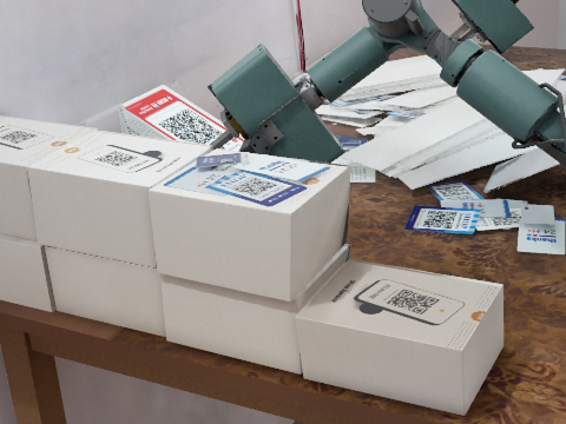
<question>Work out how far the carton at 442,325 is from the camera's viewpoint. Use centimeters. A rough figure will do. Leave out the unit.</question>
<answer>90</answer>
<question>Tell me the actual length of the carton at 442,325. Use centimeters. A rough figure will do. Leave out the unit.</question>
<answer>20</answer>
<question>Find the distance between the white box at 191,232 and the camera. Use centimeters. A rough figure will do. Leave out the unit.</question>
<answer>97</answer>
